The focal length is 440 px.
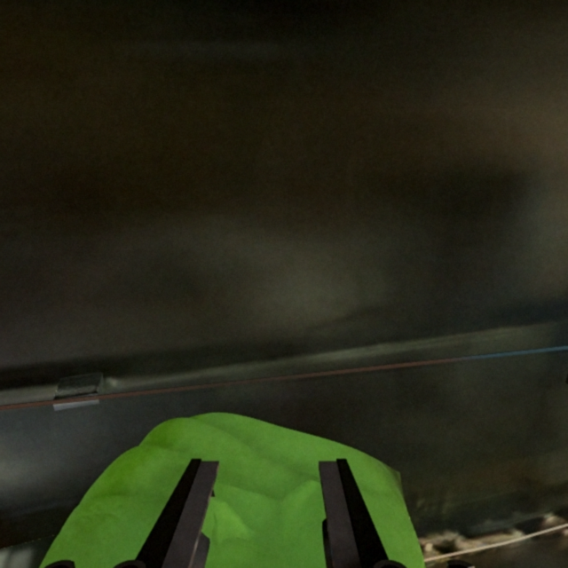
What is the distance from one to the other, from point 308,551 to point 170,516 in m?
0.054

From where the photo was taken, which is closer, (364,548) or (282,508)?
(364,548)

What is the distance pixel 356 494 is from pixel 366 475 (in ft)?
0.156

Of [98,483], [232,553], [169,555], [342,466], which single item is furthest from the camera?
[98,483]

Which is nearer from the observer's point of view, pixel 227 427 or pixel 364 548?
pixel 364 548

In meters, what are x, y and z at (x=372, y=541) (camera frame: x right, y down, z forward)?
(0.027, 0.079, 0.133)

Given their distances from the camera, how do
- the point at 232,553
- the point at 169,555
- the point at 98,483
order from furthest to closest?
the point at 98,483, the point at 232,553, the point at 169,555

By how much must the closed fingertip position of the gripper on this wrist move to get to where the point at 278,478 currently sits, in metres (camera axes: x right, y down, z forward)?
(0.004, 0.001, 0.003)

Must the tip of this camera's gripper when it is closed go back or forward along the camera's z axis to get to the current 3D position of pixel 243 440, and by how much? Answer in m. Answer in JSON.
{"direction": "forward", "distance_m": 0.037}

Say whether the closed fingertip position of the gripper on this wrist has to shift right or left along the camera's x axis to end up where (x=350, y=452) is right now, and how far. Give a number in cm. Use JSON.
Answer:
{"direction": "right", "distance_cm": 3.8}

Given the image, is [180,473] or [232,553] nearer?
[232,553]

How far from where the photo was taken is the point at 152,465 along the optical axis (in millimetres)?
200

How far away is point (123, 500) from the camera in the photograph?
0.186 meters

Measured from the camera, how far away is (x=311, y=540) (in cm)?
16.3

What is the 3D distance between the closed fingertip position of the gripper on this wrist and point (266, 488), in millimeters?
6

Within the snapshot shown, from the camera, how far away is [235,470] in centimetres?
19.8

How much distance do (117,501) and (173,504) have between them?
48 mm

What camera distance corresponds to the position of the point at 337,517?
0.479 feet

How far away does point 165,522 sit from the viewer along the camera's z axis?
14.2 centimetres

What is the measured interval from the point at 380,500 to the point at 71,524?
5.15 inches

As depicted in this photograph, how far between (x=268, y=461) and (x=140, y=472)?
0.192 ft

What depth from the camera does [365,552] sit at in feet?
0.422

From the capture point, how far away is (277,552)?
0.161 meters

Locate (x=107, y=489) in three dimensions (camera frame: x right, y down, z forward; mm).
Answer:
(-82, 95, 203)

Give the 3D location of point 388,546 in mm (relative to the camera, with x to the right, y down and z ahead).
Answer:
(41, 102, 170)

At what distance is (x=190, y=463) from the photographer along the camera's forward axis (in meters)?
0.179
